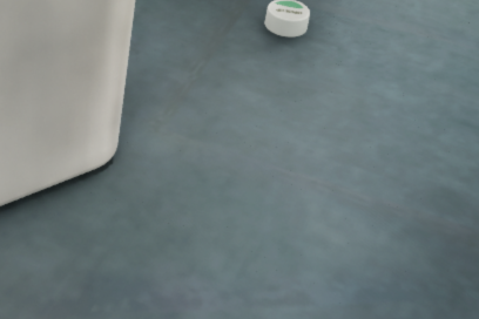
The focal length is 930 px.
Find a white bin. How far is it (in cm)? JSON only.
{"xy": [32, 43], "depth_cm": 44.6}
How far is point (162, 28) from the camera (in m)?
0.660
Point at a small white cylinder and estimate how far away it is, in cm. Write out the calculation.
Pixel: (283, 9)
Edge pixels: (266, 14), (308, 21)
Span in the image = √((308 − 266)² + (21 − 14)²) = 43 px
Physical span ≈ 3.0 cm
Distance from the camera = focal length × physical span / span in the image = 930 × 3.0 / 43 = 64.9 cm
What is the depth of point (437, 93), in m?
0.618
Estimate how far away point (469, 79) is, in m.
0.634
